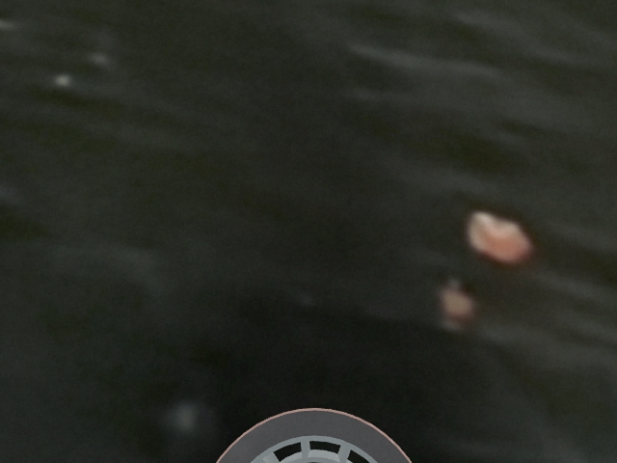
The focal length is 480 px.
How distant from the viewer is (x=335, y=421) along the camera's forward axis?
0.090 metres

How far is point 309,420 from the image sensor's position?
90mm

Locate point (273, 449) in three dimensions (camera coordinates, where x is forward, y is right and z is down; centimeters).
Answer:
(8.9, -0.6, 4.0)

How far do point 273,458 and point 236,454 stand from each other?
1.3cm

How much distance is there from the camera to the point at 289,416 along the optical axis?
9.1 cm

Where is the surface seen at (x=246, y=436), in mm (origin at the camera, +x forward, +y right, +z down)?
(90, -12, 38)

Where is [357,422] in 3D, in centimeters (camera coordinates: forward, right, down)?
(9.0, 0.9, 3.6)

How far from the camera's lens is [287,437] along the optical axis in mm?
89

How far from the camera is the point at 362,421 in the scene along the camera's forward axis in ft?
0.295

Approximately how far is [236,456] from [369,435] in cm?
2.5

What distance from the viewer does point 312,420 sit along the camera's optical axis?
90 millimetres

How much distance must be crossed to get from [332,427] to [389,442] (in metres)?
0.011

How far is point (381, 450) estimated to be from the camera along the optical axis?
0.289 ft

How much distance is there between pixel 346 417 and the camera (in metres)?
0.090

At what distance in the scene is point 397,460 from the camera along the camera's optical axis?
0.087m

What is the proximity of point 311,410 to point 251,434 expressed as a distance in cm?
1.2
